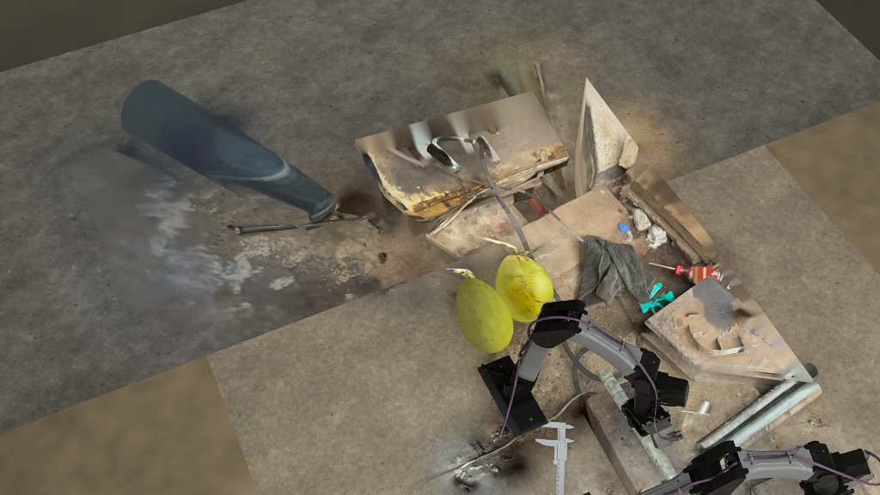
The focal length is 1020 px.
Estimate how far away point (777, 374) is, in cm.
276.9
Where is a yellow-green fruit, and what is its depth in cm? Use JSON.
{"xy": [519, 276], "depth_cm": 288.1}
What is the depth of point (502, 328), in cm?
281.1
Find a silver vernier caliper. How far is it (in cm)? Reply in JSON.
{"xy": [560, 474], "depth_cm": 266.4}
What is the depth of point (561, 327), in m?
2.352
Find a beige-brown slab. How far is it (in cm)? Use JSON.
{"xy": [722, 318], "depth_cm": 286.4}
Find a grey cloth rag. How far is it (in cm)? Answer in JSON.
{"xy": [601, 275], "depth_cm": 301.2}
